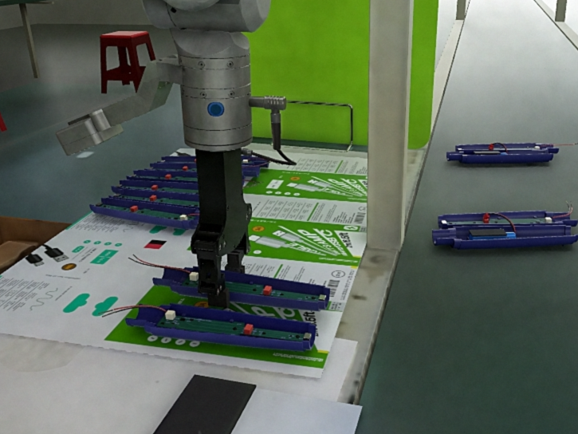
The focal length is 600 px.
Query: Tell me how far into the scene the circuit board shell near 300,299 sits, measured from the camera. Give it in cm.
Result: 55.3 cm.
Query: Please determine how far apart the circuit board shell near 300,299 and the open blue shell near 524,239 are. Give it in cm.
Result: 28.7 cm.
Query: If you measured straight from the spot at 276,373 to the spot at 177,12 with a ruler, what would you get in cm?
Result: 29.4 cm.
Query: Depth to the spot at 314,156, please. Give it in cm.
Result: 97.9 cm.
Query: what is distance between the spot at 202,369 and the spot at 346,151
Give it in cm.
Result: 59.0 cm.
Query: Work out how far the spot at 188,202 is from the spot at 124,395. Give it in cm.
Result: 35.3 cm.
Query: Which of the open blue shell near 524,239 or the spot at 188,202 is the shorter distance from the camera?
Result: The open blue shell near 524,239.
